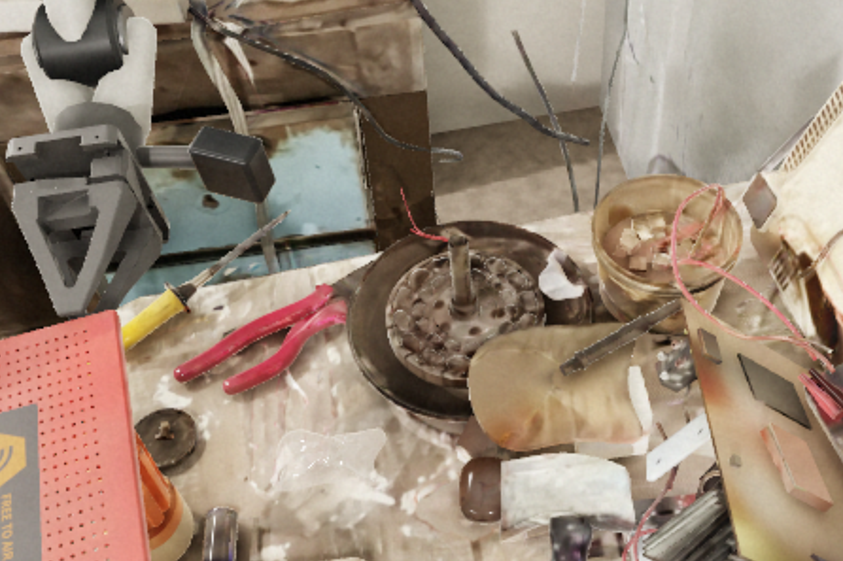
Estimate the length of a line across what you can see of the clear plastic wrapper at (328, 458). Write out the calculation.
Actual size ≈ 7.4 cm
Opposite edges: (278, 460), (375, 458)
Size in the image = sqrt((375 - 278)^2 + (460 - 458)^2) = 97 px
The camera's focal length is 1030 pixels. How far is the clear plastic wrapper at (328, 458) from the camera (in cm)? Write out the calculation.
Distance = focal length * actual size / size in the image = 1030 * 7.4 / 97 = 78.6 cm
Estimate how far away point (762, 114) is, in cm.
127.0
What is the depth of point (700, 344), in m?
0.68
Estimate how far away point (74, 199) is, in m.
0.59
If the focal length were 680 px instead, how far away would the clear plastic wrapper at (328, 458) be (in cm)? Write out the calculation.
Distance = focal length * actual size / size in the image = 680 * 7.4 / 97 = 51.9 cm
